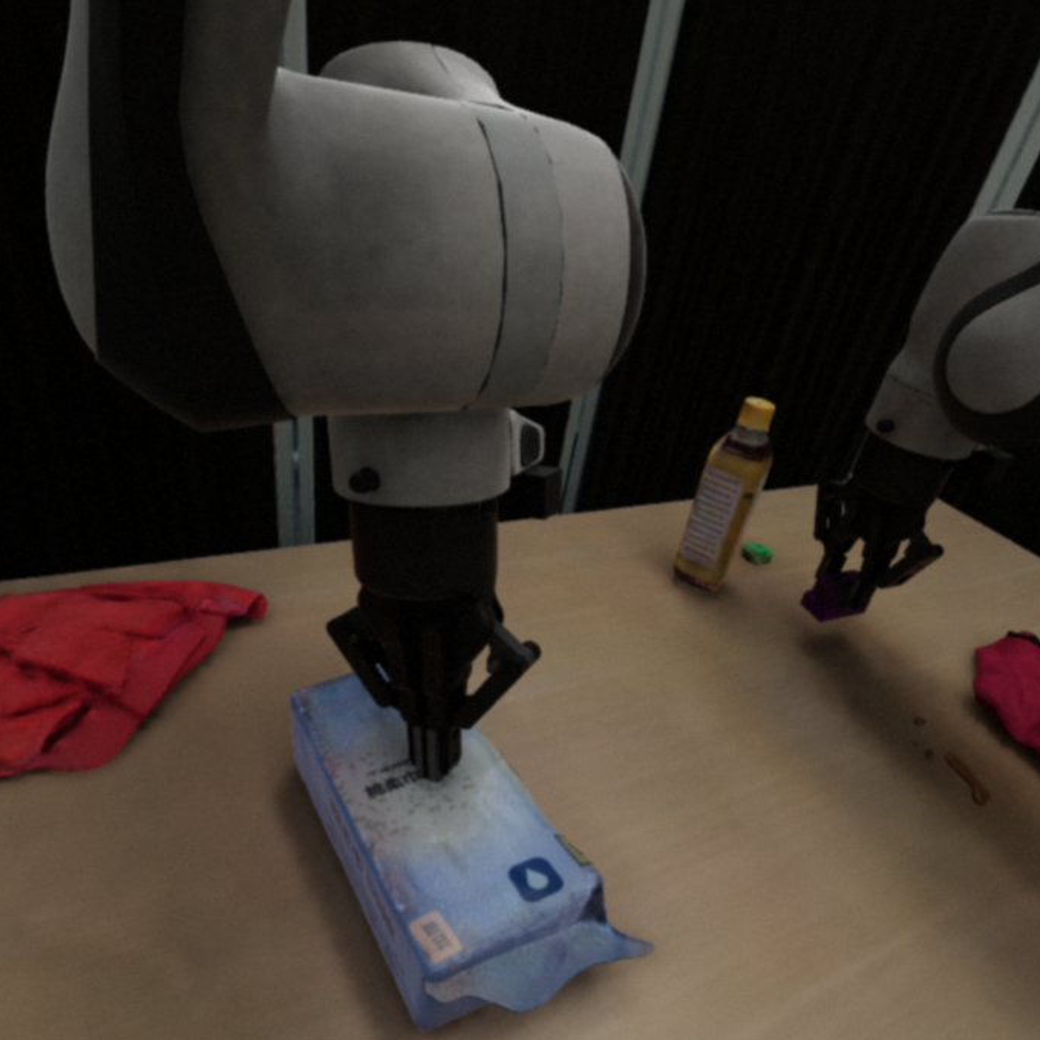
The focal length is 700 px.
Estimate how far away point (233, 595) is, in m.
0.589
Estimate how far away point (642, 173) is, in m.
1.051
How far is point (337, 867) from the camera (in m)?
0.433
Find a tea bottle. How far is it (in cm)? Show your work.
Position in the image: (728, 477)
Edge pixels: (696, 588), (750, 429)
Apparent span = √((750 − 696)² + (588 − 429)²) = 168 px
Physical span ≈ 17.9 cm
Distance = focal length × physical span / apparent span = 700 × 17.9 / 168 = 74.6 cm
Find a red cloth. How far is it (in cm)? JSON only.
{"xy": [65, 648], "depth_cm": 49.4}
